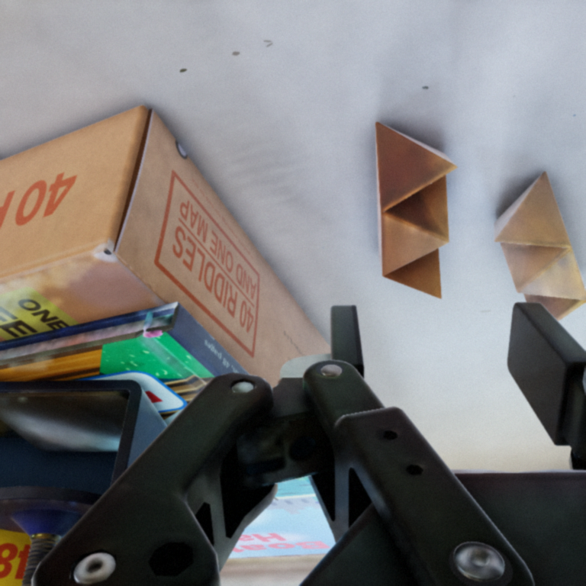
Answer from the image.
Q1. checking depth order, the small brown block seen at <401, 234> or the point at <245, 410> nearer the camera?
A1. The point at <245, 410> sits closer.

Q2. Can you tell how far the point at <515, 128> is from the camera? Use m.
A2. Roughly 0.170 meters from the viewpoint.

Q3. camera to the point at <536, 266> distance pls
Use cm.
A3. Depth: 19.2 centimeters.

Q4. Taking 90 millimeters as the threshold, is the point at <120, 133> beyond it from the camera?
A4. yes

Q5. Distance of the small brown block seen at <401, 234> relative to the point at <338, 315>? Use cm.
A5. Around 3.9 centimeters.

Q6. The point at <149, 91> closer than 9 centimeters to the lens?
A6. no

